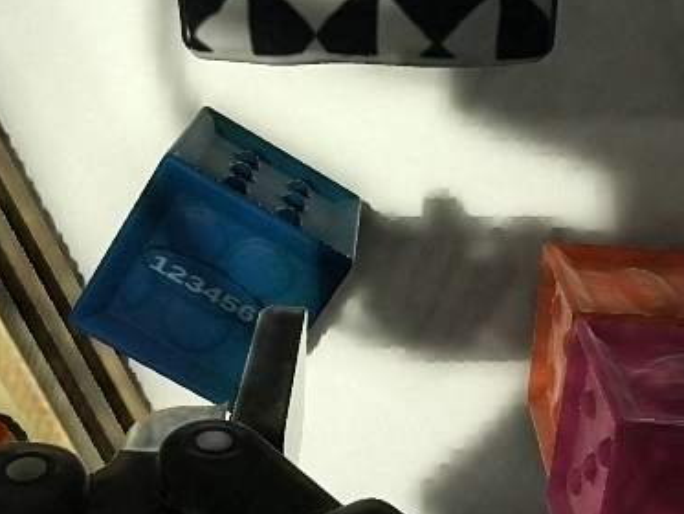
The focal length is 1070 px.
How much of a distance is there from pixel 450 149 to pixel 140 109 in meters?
0.090

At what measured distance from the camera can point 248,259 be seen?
10.56 inches

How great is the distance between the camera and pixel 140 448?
12.5 cm

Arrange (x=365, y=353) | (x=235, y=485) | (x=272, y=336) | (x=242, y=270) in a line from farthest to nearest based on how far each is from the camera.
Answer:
(x=365, y=353) → (x=242, y=270) → (x=272, y=336) → (x=235, y=485)

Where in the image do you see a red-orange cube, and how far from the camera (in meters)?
[653,272], 0.306 meters

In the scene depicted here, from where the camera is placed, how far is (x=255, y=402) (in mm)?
129

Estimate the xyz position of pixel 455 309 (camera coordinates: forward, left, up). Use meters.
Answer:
(0.326, -0.035, -0.016)

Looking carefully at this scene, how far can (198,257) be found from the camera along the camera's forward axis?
269 millimetres

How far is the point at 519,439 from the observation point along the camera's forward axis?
341 millimetres

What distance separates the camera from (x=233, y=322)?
10.86 inches

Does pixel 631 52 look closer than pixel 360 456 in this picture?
Yes

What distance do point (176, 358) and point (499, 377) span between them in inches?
4.25

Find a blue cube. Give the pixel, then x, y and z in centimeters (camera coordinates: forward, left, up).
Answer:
(211,252), at (26.8, 3.3, 0.1)

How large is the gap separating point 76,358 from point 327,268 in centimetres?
8.7

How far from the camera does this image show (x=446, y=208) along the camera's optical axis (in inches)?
12.40

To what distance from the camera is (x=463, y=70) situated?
30.0 cm

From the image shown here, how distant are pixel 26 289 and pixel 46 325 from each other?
12 mm

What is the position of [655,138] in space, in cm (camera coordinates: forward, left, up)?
(30.5, -9.0, 3.4)

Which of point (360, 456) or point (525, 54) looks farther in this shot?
point (360, 456)
